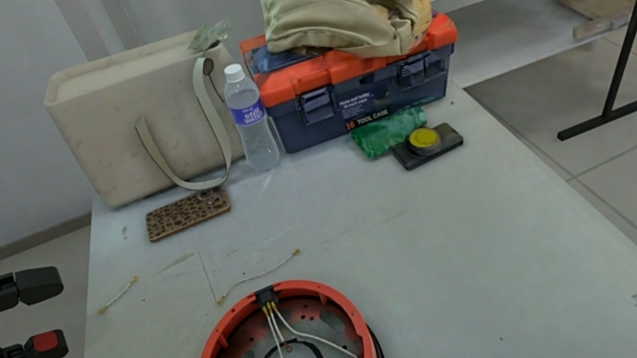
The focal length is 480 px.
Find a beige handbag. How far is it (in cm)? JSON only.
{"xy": [115, 104], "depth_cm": 83.0}
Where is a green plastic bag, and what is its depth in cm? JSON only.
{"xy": [364, 137], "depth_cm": 94.5}
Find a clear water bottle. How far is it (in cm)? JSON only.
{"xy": [259, 152], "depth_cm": 91.6}
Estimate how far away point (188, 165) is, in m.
0.935
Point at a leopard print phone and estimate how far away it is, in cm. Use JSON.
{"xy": [219, 203], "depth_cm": 88.2}
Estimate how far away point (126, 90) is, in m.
0.828
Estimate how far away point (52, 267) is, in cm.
71.0
